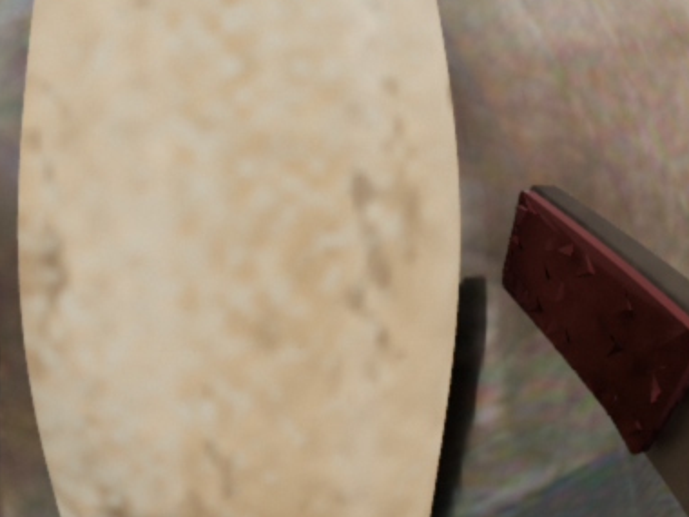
### What's the distance to point (64, 456) from the camera position?
6.7 centimetres

### Could you estimate how far point (191, 151) is from the camera?
6.6 centimetres

### Could you estimate how far the light brown wood slat @ (292, 78) is from the camera?
6.8 centimetres

